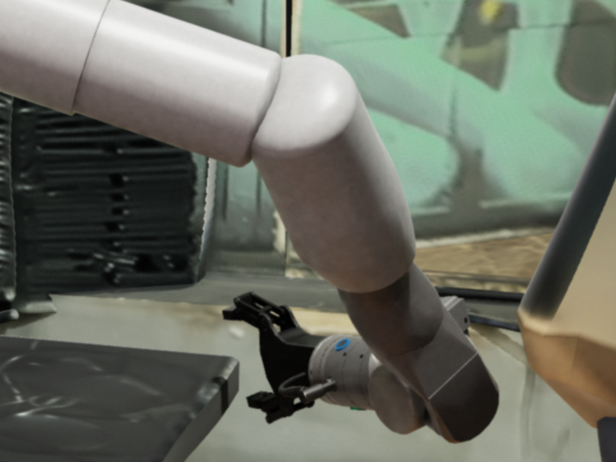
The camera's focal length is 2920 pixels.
- Please tell me whether the black laptop at x=84, y=458 or the black hanger at x=447, y=291 is farther from the camera.
- the black hanger
- Please tell me the depth of point x=492, y=155 as seen from the camera.
- 3.52 metres
- Compute the depth of point x=429, y=141 in camera coordinates.
- 3.47 metres
- Give the 3D distance separating the black laptop at x=84, y=458 and point x=134, y=283.
- 1.06 metres
- What's the spatial distance between the black hanger at x=447, y=291 and point x=492, y=155?
- 0.24 metres
